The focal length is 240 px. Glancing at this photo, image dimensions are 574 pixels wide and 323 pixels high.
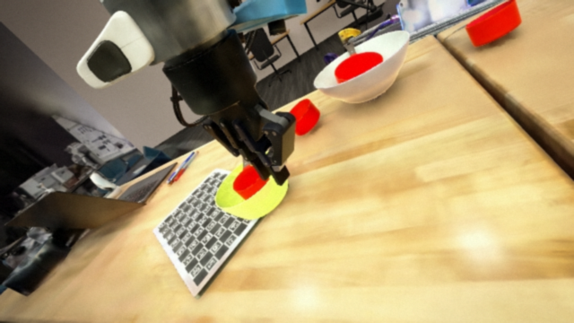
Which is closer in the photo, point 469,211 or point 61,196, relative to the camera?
point 469,211

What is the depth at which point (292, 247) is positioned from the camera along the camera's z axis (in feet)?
0.94

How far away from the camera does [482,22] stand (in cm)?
35.6

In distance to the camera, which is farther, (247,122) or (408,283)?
(247,122)

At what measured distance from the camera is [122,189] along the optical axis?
111.3cm

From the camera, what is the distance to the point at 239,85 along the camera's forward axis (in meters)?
0.21

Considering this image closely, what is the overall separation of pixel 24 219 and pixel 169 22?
2.807 ft

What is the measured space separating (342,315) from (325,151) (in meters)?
0.25

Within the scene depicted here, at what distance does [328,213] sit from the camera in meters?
0.29

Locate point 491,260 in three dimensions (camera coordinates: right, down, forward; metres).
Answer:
(0.148, 0.072, 0.174)

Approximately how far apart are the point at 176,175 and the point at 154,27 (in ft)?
2.17

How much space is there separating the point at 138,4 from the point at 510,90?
15.22 inches

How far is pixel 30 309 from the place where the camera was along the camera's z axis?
600 mm

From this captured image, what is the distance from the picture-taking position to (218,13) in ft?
0.59

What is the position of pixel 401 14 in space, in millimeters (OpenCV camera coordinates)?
(325, -416, 684)

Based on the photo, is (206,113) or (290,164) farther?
(290,164)

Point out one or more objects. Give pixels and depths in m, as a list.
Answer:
- laptop (85,217): 0.739 m
- red measuring cup (486,27): 0.356 m
- white bowl (395,46): 0.441 m

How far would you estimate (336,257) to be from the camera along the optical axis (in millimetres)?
244
